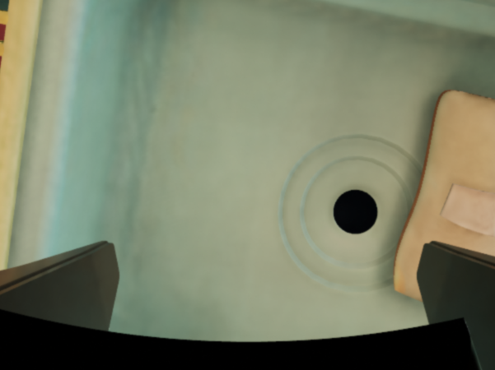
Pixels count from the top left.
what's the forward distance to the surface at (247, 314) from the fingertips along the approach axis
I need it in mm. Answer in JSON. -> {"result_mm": 58}
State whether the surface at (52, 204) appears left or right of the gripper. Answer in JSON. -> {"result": "left"}
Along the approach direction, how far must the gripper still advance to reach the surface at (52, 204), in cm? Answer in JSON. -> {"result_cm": 3.7}
